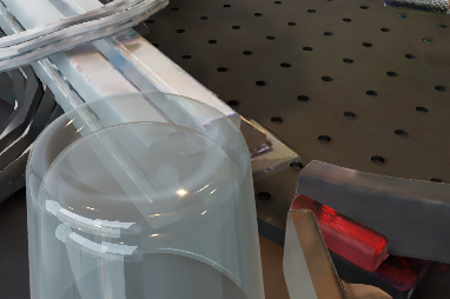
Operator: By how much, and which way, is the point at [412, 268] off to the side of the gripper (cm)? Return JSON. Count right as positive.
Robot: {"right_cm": 9.6}
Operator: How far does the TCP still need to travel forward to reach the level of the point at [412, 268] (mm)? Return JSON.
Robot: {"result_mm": 16}
